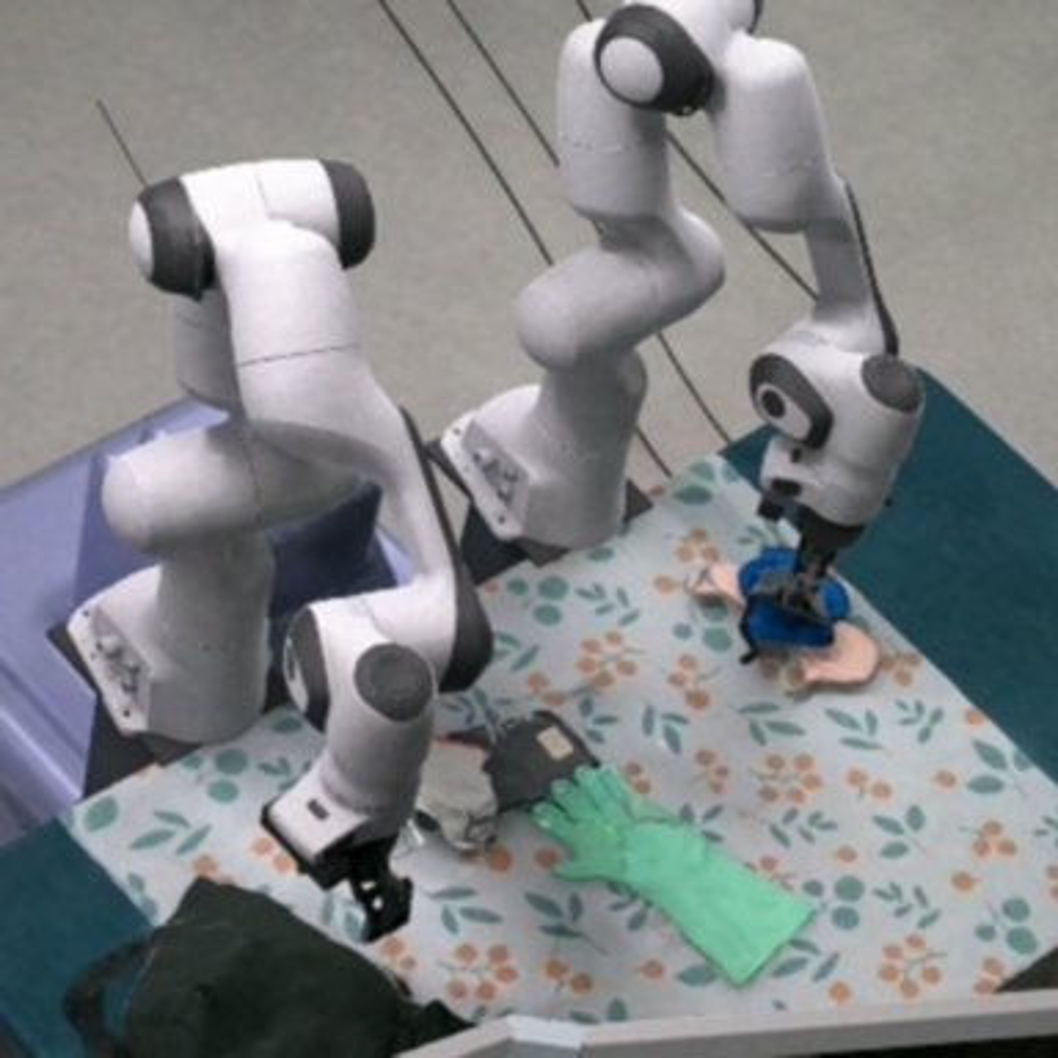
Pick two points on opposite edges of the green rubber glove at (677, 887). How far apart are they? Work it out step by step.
Physical size ≈ 26.6 cm
Endpoints: (562, 806), (774, 955)
Apparent size = √((774 - 562)² + (955 - 806)²) = 259 px
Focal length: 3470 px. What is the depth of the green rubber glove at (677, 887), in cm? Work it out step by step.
Distance from the camera = focal length · physical size / apparent size = 3470 · 26.6 / 259 = 356.4 cm
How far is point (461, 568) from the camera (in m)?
3.026
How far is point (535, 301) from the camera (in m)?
3.511
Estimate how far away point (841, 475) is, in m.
3.523
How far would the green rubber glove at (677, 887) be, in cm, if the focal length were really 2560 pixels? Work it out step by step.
Distance from the camera = focal length · physical size / apparent size = 2560 · 26.6 / 259 = 262.9 cm
